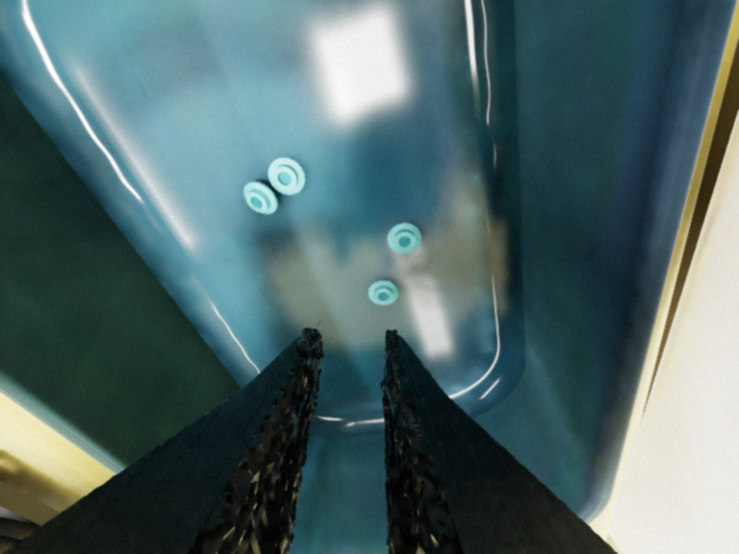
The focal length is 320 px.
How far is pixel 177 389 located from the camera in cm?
11.4

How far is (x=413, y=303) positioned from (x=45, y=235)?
4.48 inches

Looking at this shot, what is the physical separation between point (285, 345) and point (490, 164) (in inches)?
4.31

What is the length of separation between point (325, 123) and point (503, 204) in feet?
0.20

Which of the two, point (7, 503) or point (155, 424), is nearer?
point (155, 424)

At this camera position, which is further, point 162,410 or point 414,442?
point 162,410

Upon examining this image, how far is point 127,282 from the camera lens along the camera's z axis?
104mm

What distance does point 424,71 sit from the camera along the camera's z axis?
0.278 ft

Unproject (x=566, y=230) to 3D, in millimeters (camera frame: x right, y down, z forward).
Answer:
(43, -10, 69)

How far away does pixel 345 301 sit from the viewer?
12.8 cm

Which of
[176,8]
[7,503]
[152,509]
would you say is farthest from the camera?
[7,503]

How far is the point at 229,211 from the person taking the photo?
0.357ft

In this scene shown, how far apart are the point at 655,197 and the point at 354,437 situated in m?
0.16

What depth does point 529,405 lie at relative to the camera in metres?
0.13

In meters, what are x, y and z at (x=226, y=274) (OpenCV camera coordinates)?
(-0.055, -0.001, 0.123)

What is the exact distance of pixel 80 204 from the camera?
0.09m

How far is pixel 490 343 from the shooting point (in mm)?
137
